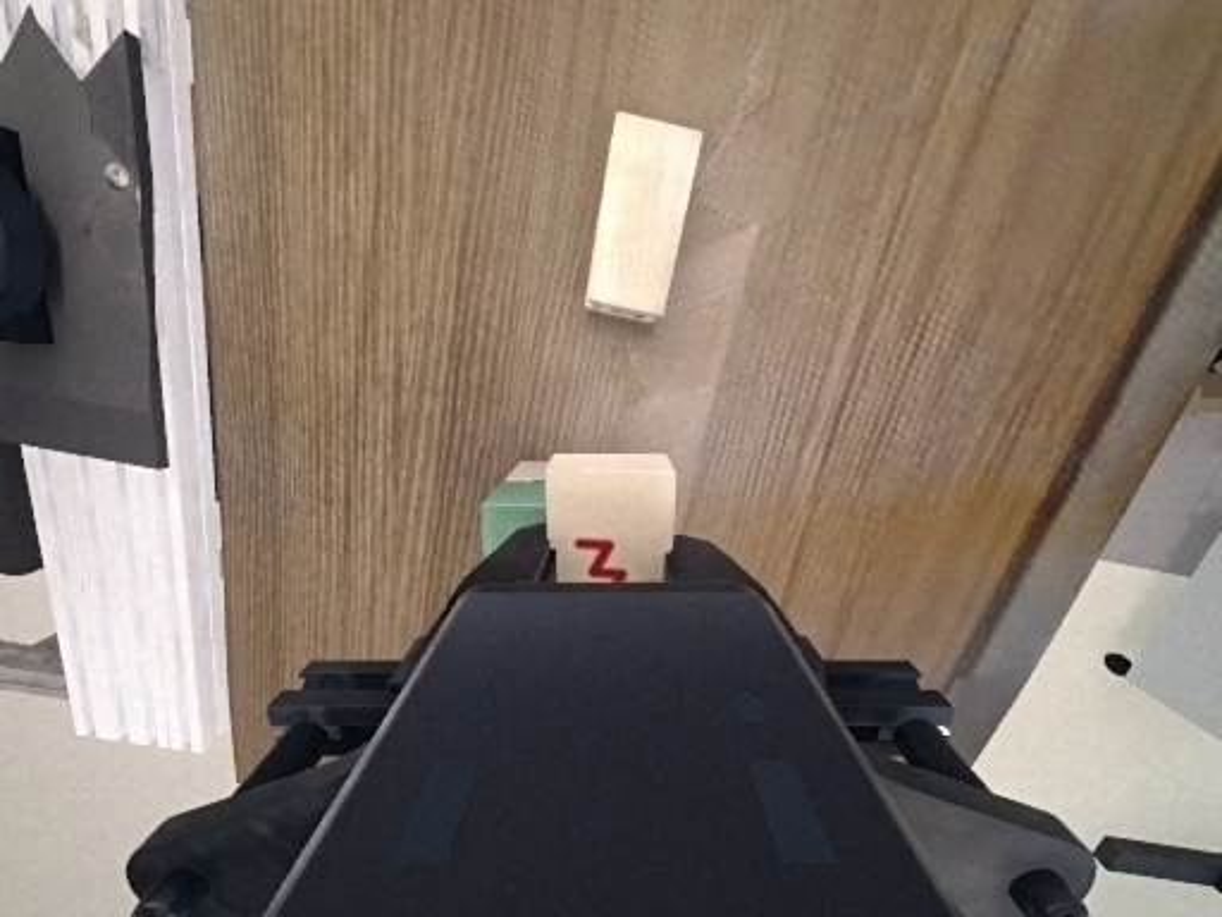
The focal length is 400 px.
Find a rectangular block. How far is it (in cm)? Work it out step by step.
Pixel: (655, 154)
Opposite edges: (601, 207), (682, 224)
Span in pixels = sqrt((682 - 601)**2 + (224 - 207)**2) = 83 px
Actual span ~ 2.9 cm
Depth = focal length * actual span / span in pixels = 400 * 2.9 / 83 = 14.0 cm
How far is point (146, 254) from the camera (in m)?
0.179
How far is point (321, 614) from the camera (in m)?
0.220
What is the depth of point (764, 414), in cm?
19.0
